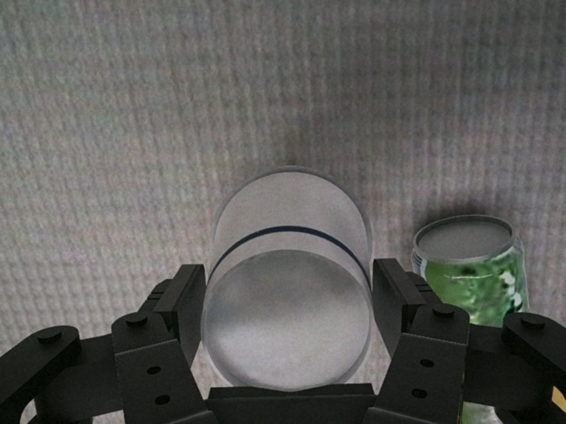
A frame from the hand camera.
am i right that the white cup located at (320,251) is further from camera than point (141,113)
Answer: No
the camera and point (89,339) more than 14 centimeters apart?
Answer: No
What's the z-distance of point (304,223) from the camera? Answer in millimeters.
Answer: About 139 millimeters from the camera.
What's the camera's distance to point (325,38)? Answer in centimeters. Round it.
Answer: Estimated at 23 centimeters.
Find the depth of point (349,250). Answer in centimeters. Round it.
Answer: That's 14 centimeters.
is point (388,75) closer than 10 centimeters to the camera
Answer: No
